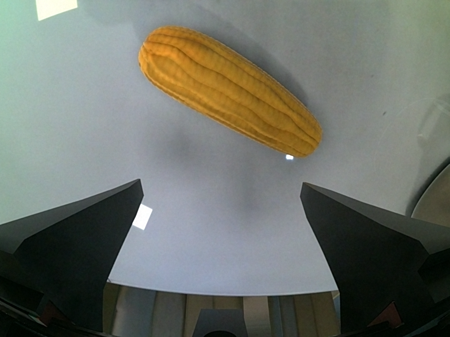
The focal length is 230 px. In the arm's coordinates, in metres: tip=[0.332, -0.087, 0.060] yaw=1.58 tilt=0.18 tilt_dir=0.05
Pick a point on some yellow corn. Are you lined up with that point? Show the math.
Yellow corn: pixel (215, 75)
Spot straight below the gripper: (222, 121)
Gap right in the picture ≈ -0.005 m
Gap up in the picture ≈ 0.038 m
Picture right, in the arm's axes = (cos(yaw), sin(yaw)) = (cos(1.58), sin(1.58)) = (-0.009, 1.000)
Picture up, in the arm's axes = (-sin(yaw), cos(yaw)) = (-1.000, -0.009)
Move = gap right * picture right + gap up * picture up = -0.005 * (-0.009, 1.000) + 0.038 * (-1.000, -0.009) = (-0.038, -0.005) m
New position = tip + move = (0.332, -0.087) + (-0.038, -0.005) = (0.294, -0.092) m
Length of the move = sqrt((-0.038)^2 + (-0.005)^2) = 0.038 m
Lined up (within 0.02 m)? 0.038 >= 0.02, so no
